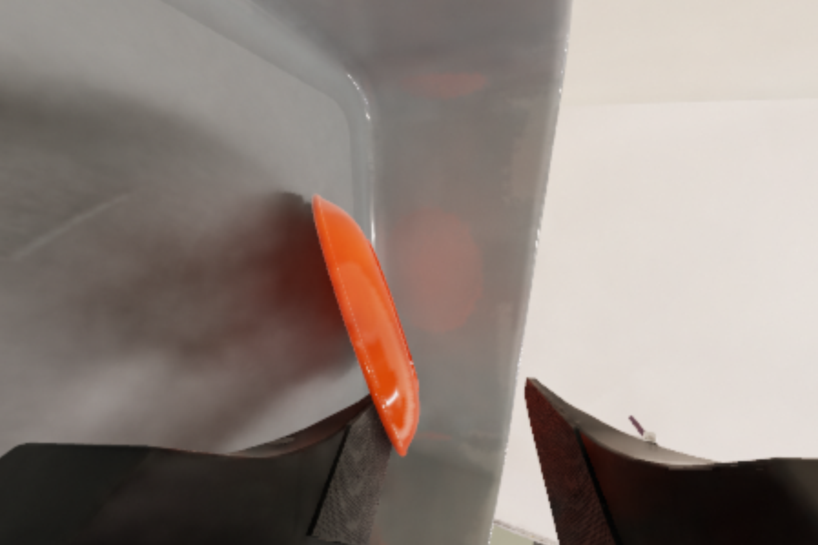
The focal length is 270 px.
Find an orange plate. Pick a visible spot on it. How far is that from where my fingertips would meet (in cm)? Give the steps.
Where the fingertips would meet: at (463, 377), depth ~ 14.0 cm
Orange plate: at (372, 349), depth ~ 10.0 cm
Forward = object depth - fingertip depth = 10.0 - 14.0 = -4.0 cm
Right of the fingertips ~ -3.6 cm
Down from the fingertips ~ -2.0 cm
Distance = sqrt(forward**2 + right**2 + down**2) = sqrt((-4.0)**2 + (-3.6)**2 + (-2.0)**2) = 5.7 cm
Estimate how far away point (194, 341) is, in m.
0.129
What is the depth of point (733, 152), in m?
0.442
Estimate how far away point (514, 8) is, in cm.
14.3
